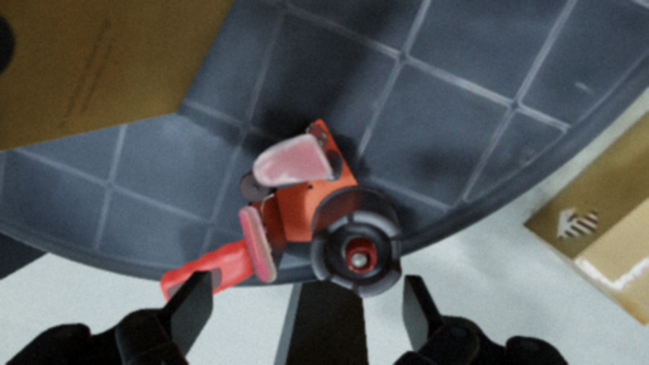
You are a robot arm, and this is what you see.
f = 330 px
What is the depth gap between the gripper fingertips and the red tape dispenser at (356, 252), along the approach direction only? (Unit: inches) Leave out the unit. 3.2
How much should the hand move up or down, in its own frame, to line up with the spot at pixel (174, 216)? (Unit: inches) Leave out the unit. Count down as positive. 0.6
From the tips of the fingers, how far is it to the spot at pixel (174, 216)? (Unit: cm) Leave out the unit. 20.7
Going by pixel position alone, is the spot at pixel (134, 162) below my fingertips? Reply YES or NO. NO
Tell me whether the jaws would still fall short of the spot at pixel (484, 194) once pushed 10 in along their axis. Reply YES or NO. NO
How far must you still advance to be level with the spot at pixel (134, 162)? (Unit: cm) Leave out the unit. 14.7
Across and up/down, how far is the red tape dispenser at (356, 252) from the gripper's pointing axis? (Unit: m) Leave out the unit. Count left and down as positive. (-0.029, 0.021)
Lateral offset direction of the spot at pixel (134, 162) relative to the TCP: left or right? left
